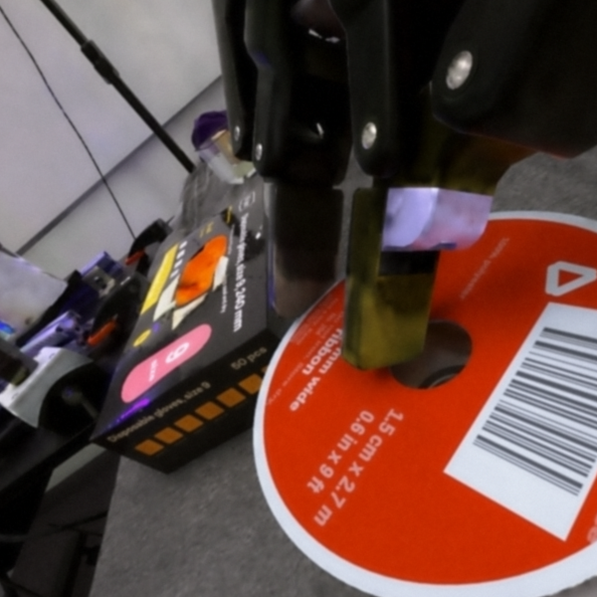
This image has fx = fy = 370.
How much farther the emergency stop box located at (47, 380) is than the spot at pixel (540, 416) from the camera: 0.343 m.
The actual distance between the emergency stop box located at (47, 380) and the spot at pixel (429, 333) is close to 0.423 m.
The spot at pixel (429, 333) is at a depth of 0.097 m.
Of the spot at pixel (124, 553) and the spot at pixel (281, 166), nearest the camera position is the spot at pixel (281, 166).
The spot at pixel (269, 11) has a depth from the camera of 0.094 m.
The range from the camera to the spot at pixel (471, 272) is 0.093 m.
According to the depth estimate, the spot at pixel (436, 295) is 0.095 m from the camera.
